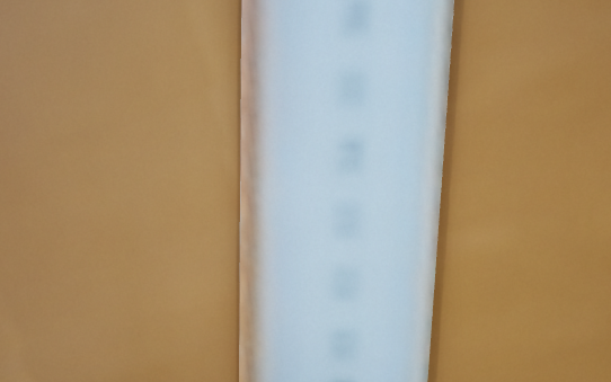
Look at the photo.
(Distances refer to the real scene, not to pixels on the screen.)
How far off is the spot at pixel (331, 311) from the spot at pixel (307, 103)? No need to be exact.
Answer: 3 centimeters
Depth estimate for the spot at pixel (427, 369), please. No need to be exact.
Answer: 13 centimeters
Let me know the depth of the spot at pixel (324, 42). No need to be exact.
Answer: 12 centimeters
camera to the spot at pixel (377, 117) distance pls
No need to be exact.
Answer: 12 centimeters
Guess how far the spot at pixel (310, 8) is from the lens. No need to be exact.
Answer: 11 centimeters
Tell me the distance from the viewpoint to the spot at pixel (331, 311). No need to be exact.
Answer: 13 centimeters
